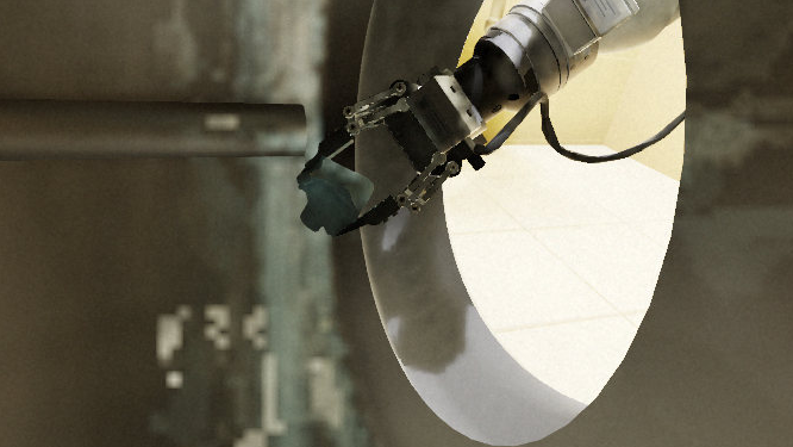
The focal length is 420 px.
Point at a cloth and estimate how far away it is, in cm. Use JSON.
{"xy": [337, 182], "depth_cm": 32.7}
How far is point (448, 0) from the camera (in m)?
0.341
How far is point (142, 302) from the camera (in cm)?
41.6
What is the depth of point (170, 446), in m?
0.339
